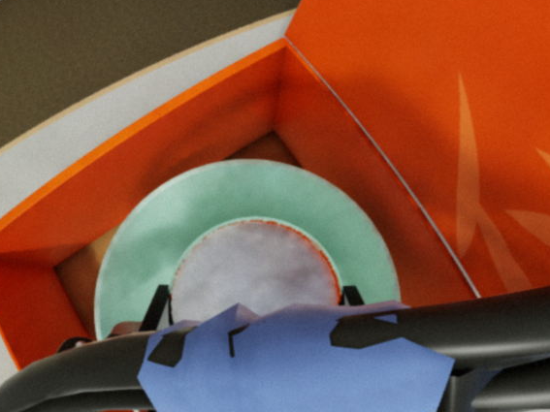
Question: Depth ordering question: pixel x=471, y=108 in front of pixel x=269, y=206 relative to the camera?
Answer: yes

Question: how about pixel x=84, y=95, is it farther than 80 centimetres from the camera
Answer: yes

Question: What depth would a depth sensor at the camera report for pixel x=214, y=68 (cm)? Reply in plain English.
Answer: Looking through the camera, pixel x=214, y=68 is about 28.2 centimetres away.

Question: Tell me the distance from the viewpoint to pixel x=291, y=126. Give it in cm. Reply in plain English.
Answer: The distance between the lens and pixel x=291, y=126 is 23.7 centimetres.

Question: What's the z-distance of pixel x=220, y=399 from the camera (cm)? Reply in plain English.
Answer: The image puts pixel x=220, y=399 at a depth of 2.3 centimetres.

